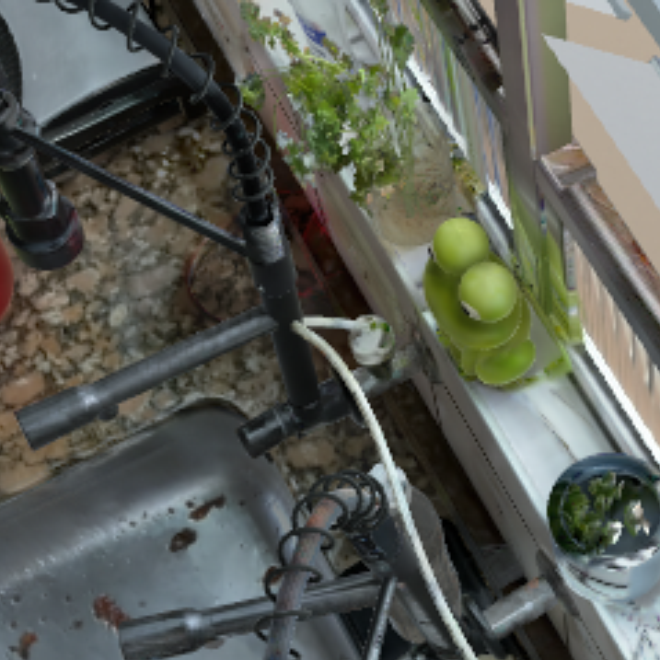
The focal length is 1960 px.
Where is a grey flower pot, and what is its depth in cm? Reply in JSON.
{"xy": [622, 506], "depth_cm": 116.4}
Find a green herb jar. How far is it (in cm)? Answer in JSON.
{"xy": [393, 186], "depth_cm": 123.8}
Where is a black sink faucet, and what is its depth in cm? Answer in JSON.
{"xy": [376, 542], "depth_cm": 104.7}
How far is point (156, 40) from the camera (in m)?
1.03
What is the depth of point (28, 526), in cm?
161.5
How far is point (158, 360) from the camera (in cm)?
119.2
